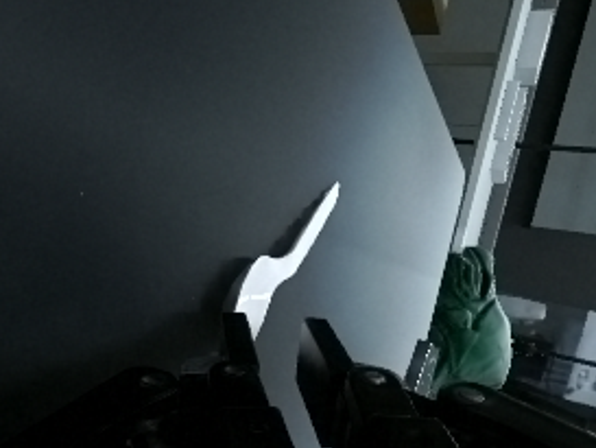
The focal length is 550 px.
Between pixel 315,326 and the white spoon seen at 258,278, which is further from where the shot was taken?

The white spoon seen at 258,278 sits farther back.

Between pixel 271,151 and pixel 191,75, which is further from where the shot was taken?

Pixel 271,151 sits farther back.

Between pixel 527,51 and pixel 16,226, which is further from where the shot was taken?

Pixel 527,51 sits farther back.

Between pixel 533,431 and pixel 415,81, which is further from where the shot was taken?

Pixel 415,81 sits farther back.

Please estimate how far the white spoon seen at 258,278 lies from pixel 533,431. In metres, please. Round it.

It's about 0.11 m.

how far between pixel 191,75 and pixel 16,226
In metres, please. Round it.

It's about 0.07 m.

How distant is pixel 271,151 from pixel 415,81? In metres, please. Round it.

Looks like 0.25 m.

